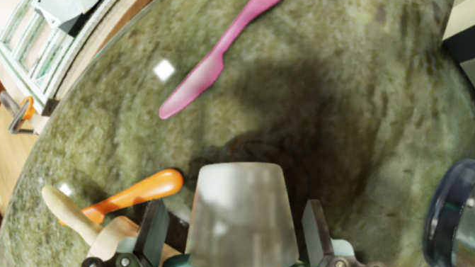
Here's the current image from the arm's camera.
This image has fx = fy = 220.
Measured from the fingertips, the pink knife at (212, 73) is 4.2 inches away.
Measured from the fingertips, the orange knife at (167, 185) is 2.9 inches away.
In the photo, the surface at (388, 27) is found to the right of the gripper.
The TCP must translate sideways to align with the surface at (78, 103), by 6.6 inches to the left.
Along the tool axis, the surface at (388, 27) sits beyond the tool tip by 5.3 inches.
